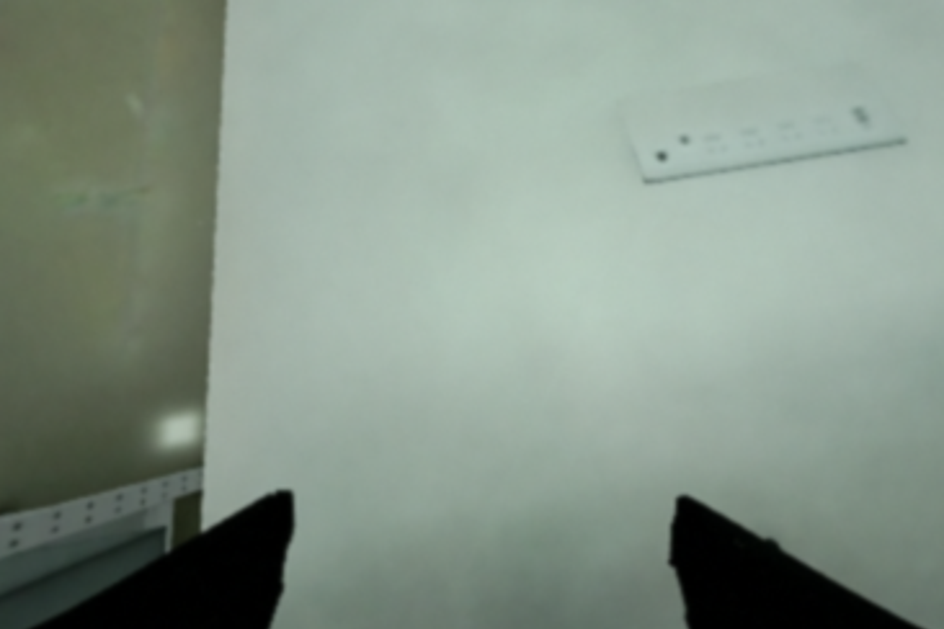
How far away does the rectangular panel sit from the point where this was shot? Roughly is fine. Reply in plain English.
Roughly 44 cm.
What does the rectangular panel measure lengthwise? Roughly is fine. Reply in plain English.
Around 30 cm long.
